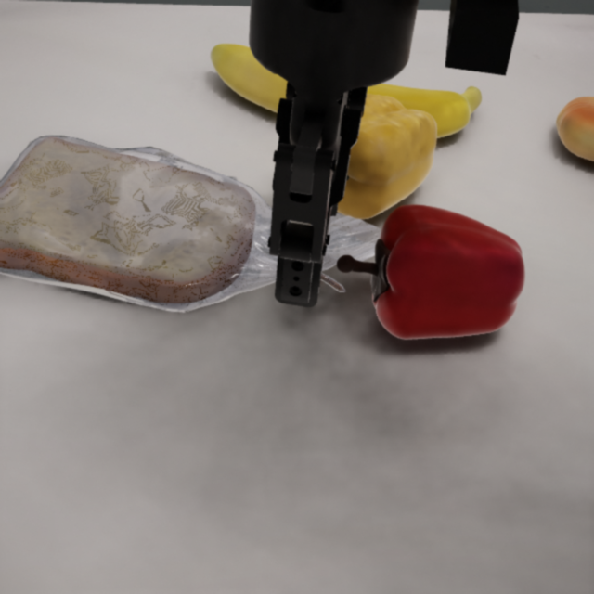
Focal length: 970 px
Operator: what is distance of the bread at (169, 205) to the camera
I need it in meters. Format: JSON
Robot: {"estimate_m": 0.552}
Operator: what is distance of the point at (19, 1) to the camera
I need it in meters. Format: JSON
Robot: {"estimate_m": 0.804}
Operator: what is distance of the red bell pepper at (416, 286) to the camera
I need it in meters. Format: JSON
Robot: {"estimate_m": 0.475}
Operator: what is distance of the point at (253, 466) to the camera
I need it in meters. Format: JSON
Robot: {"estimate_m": 0.434}
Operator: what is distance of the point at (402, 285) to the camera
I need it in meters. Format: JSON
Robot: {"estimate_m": 0.477}
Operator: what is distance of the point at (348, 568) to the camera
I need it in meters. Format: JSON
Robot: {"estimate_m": 0.396}
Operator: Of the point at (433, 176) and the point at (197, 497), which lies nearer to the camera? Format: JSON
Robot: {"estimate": "point at (197, 497)"}
